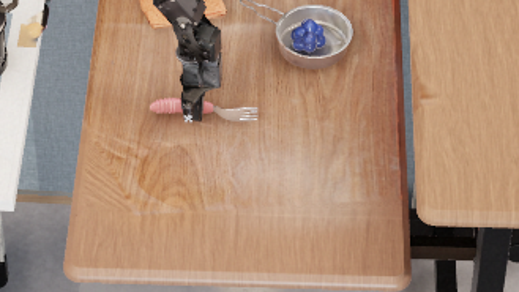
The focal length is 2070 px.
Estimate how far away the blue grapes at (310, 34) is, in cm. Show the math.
Real size ≈ 4.2 cm
Endpoints: (292, 40), (323, 31)
Apparent size = √((323 - 292)² + (40 - 31)²) = 32 px
Depth = focal length · real size / apparent size = 2070 · 4.2 / 32 = 271.7 cm
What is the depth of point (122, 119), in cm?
261.9
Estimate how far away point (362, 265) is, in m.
2.438
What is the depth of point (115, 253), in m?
2.461
